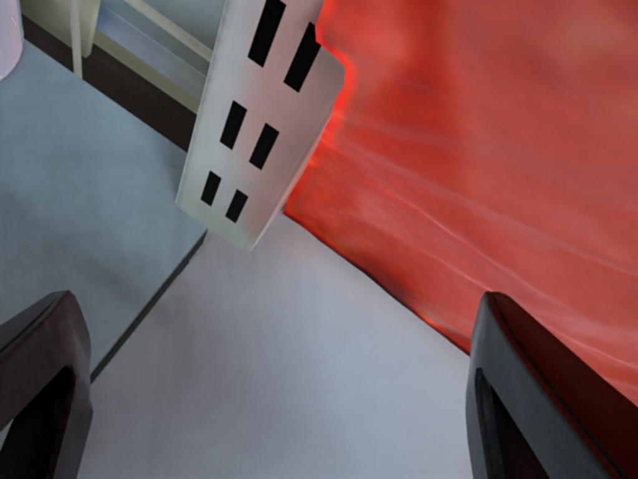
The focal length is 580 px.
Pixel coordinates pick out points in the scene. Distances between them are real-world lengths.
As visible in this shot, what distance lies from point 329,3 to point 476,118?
3.2cm

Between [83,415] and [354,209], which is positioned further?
[354,209]

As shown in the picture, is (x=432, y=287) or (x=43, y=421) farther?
(x=432, y=287)

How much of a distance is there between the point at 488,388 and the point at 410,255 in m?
0.092

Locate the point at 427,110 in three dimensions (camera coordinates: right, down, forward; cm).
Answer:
(2.0, -2.4, 10.8)

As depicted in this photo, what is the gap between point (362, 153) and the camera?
0.135 meters

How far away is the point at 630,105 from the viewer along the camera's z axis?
0.078 meters

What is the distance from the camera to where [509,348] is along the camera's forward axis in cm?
7.8

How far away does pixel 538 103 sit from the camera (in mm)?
91

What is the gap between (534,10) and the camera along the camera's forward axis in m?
0.075

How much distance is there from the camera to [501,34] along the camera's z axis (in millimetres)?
85

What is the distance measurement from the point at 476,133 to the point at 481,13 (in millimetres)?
25

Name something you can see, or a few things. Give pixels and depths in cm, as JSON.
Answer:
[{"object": "wire mesh", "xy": [147, 8], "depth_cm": 17.1}]

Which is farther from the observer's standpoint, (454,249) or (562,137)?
(454,249)

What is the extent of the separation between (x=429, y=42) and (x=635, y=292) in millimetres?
70

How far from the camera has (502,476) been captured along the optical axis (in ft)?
0.282

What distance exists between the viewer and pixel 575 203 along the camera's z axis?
10.8 centimetres

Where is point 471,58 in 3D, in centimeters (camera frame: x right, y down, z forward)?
(2.4, -2.9, 9.3)
